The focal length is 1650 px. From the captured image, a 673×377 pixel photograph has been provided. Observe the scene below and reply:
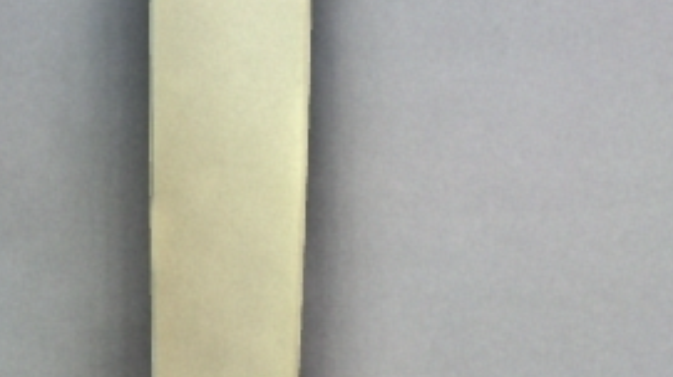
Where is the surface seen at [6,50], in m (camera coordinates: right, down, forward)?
(-0.025, -0.011, 0.125)

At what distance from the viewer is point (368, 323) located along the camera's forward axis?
5.42 inches

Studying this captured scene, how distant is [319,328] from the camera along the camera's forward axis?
0.451 ft

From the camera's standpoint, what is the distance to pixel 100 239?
132 millimetres

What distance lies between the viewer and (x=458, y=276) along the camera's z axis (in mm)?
137

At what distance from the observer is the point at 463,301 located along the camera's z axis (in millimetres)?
138

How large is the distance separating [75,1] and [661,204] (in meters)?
0.050

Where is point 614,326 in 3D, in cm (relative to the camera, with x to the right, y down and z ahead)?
(2.3, 1.2, 14.0)

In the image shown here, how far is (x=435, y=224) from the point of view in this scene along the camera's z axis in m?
0.135

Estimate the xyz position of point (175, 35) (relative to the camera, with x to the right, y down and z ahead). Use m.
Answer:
(-0.012, -0.011, 0.118)

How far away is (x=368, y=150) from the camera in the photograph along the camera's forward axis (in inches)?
5.17

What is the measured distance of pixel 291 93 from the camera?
0.120 meters

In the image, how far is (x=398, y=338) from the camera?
0.139 metres

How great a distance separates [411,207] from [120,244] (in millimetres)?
24

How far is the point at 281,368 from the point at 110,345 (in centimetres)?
1.7
